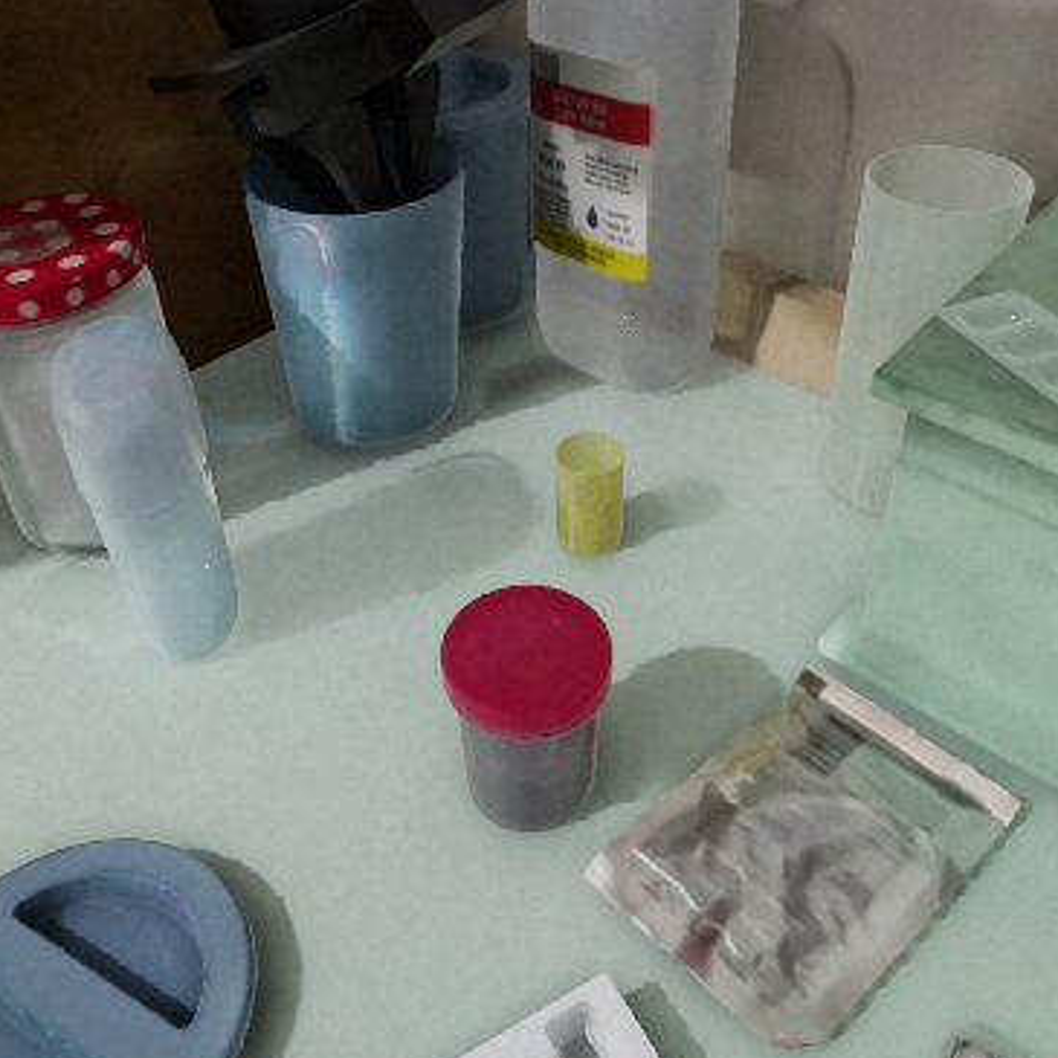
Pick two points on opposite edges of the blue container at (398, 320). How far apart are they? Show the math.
Real span ~ 7.8 cm
Edges: (269, 307), (460, 283)
Apparent span = sqrt((460 - 269)**2 + (307 - 283)**2) = 193 px
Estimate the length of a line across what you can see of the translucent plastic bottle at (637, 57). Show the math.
Real span ~ 8.2 cm
Edges: (528, 57), (736, 57)
Apparent span = 736 - 528 = 208 px
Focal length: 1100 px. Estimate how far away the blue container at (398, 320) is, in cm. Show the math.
Distance from the camera = focal length * real span / apparent span = 1100 * 7.8 / 193 = 44.5 cm
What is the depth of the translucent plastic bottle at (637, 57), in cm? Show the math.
Distance from the camera = focal length * real span / apparent span = 1100 * 8.2 / 208 = 43.4 cm
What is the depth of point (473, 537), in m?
0.428
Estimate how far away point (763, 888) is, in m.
0.301
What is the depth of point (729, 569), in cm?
40.7
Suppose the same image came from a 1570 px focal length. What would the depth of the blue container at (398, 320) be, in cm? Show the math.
Distance from the camera = focal length * real span / apparent span = 1570 * 7.8 / 193 = 63.5 cm
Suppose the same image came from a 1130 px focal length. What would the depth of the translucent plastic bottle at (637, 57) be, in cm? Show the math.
Distance from the camera = focal length * real span / apparent span = 1130 * 8.2 / 208 = 44.5 cm
